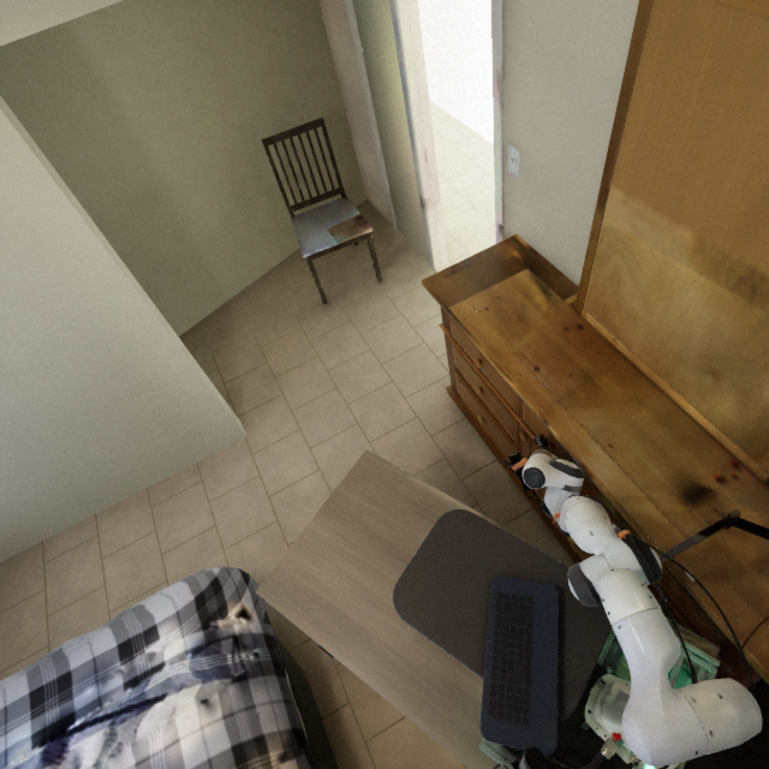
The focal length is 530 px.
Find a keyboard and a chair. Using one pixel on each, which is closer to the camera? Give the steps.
Keyboard: at (520, 691), depth ≈ 123.5 cm
Chair: at (351, 234), depth ≈ 324.8 cm
Comparison: 123.5 < 324.8
Closer to the camera: keyboard
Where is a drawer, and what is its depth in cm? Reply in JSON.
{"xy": [466, 371], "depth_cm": 244.9}
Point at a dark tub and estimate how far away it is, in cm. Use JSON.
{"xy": [469, 543], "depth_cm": 149.1}
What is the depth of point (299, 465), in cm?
283.8
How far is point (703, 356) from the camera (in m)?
1.527
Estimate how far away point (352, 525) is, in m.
1.791
